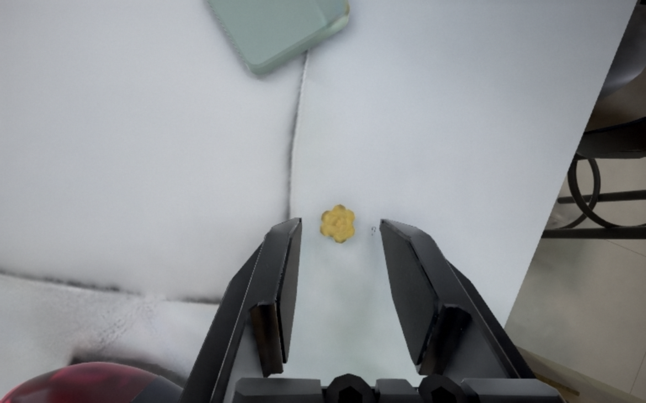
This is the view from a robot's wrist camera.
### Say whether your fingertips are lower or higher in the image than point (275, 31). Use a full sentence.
In the image, the fingertips appear lower than point (275, 31).

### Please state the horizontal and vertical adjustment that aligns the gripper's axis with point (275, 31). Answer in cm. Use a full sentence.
The sideways and vertical offset from the gripper's axis to point (275, 31) is 2.9 cm to the left and 7.3 cm up.

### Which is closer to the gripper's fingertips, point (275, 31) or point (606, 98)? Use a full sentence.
When point (275, 31) and point (606, 98) are compared by distance to the fingertips, the closer is point (275, 31).

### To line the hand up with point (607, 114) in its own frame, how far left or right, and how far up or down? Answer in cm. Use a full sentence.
In the gripper frame, pointing the fingers straight at point (607, 114) calls for a shift of 20.5 cm to the right and 2.7 cm up.

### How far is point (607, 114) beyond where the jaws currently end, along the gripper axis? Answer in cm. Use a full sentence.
Moving straight along its axis, the tool tip reaches the level of point (607, 114) after 10.5 cm.

